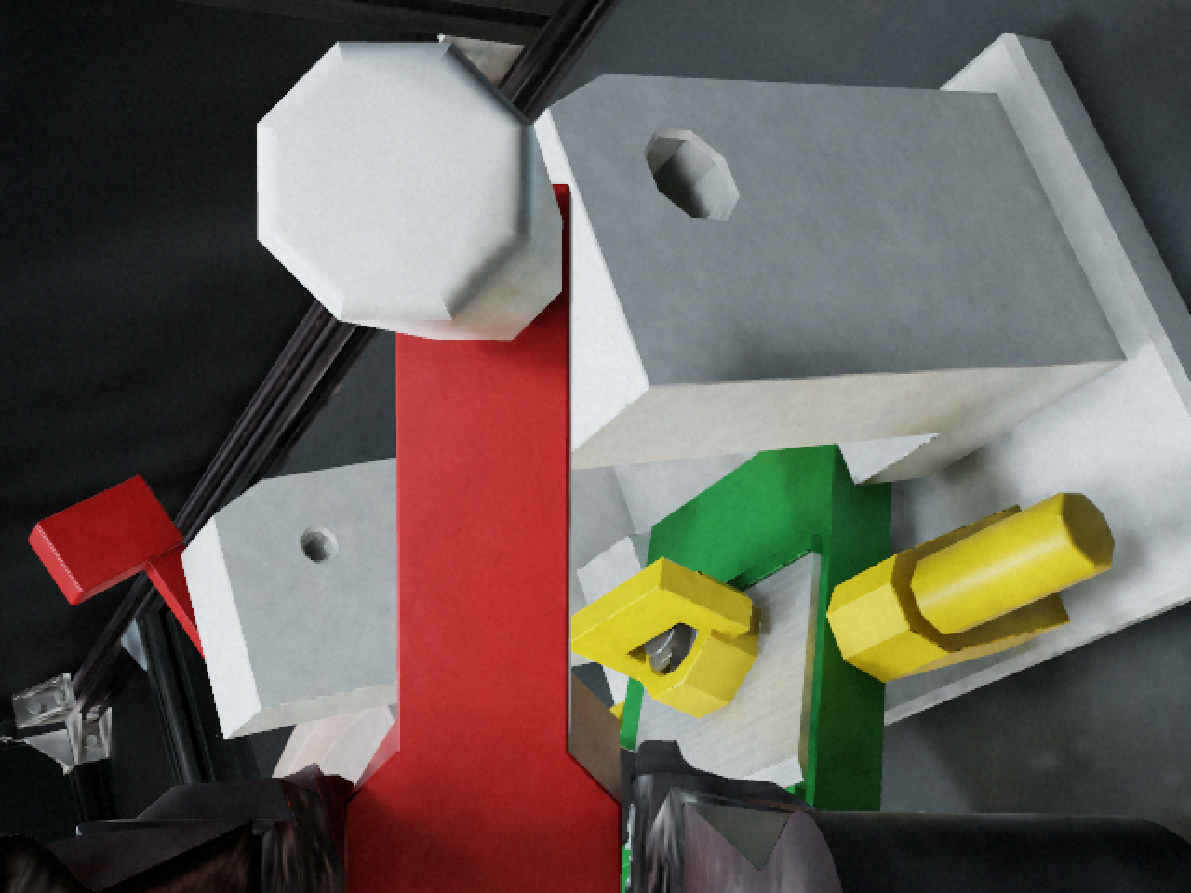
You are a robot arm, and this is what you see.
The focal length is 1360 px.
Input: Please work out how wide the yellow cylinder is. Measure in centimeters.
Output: 1.5 cm
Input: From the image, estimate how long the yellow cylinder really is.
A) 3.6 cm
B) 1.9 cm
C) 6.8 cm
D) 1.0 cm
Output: A
